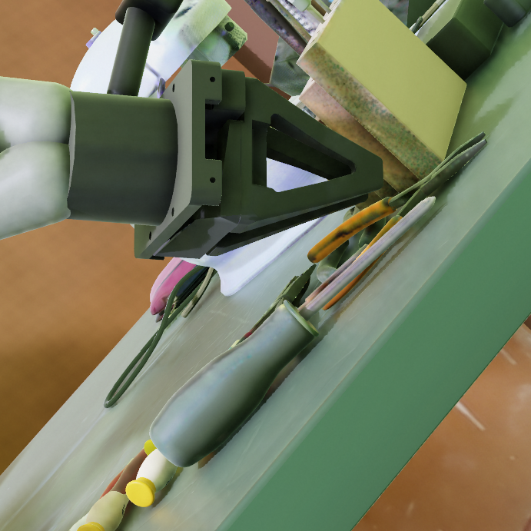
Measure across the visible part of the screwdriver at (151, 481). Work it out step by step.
Actual size ≈ 1.4 cm
Edge pixels: (138, 471), (162, 489)
Size in the image = sqrt((162 - 138)^2 + (489 - 471)^2) = 30 px
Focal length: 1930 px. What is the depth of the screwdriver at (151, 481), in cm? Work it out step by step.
Depth = focal length * actual size / size in the image = 1930 * 1.4 / 30 = 90.1 cm
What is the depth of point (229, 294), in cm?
118.8
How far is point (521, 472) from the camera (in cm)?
243.7
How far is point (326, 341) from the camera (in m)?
0.85
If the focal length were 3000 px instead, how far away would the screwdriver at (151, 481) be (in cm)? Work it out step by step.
Depth = focal length * actual size / size in the image = 3000 * 1.4 / 30 = 140.0 cm
